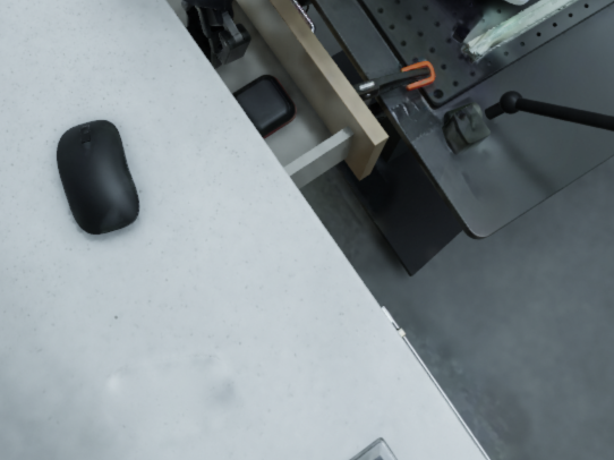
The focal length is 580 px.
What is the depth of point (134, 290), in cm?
53.7
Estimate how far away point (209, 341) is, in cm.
53.3
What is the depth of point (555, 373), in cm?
141.2
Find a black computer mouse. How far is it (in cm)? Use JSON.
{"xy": [109, 184], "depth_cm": 52.3}
